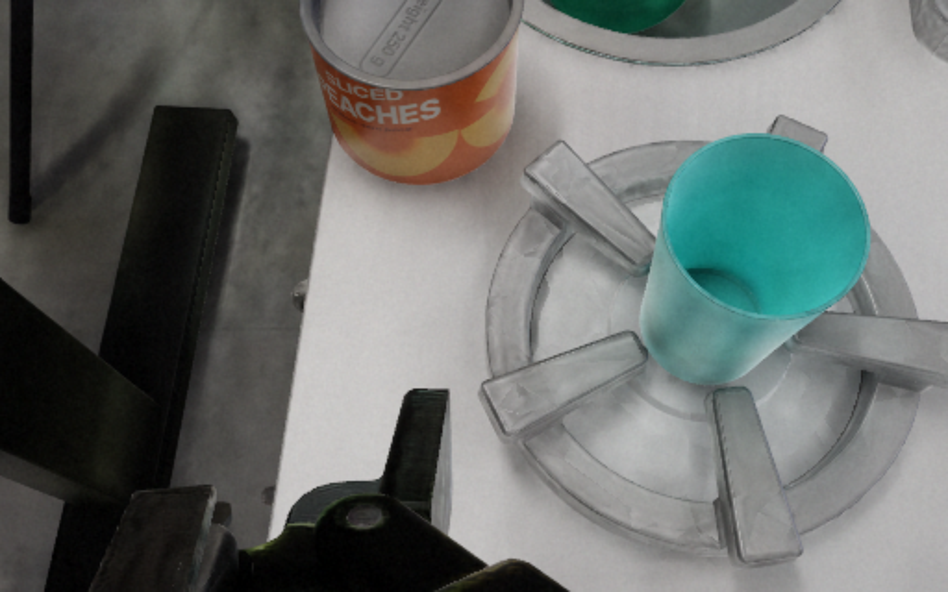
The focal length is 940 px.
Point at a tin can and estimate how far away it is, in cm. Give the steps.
Location: (428, 132)
Edges: (329, 116), (514, 103)
Apparent size = sqrt((514 - 329)^2 + (116 - 103)^2) = 185 px
True size: about 5.9 cm
Depth = focal length * true size / apparent size = 940 * 5.9 / 185 = 30.0 cm
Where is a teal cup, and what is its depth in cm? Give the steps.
Location: (750, 202)
Edges: (640, 325), (840, 168)
Apparent size = sqrt((840 - 640)^2 + (325 - 168)^2) = 254 px
True size: about 7.0 cm
Depth = focal length * true size / apparent size = 940 * 7.0 / 254 = 25.9 cm
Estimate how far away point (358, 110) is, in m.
0.281
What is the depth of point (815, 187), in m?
0.236
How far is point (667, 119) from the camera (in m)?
0.326
